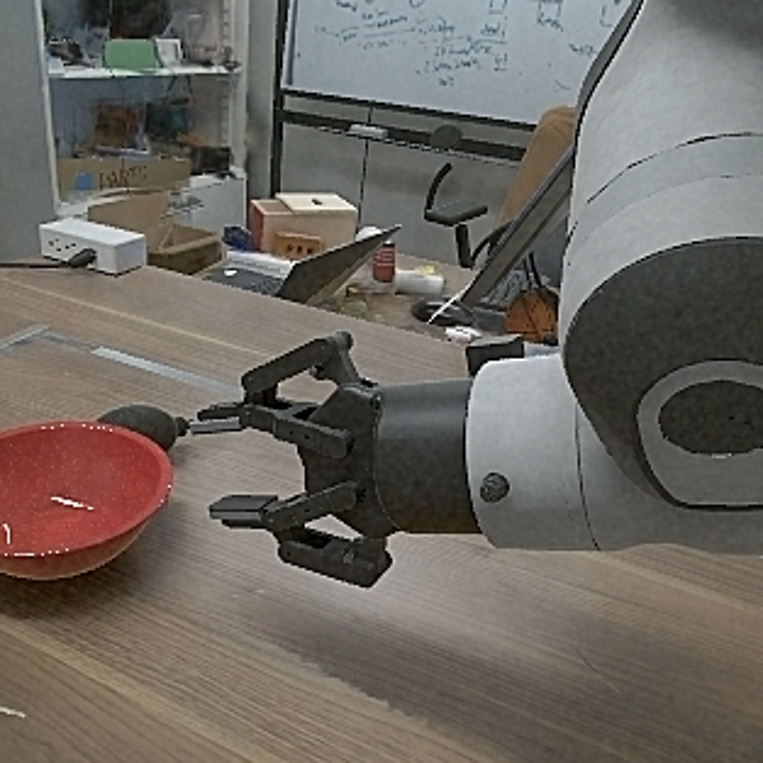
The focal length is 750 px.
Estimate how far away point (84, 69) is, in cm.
206.3
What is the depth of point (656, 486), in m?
0.245
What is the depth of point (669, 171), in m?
0.219
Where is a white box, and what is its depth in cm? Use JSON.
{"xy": [81, 235], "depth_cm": 105.4}
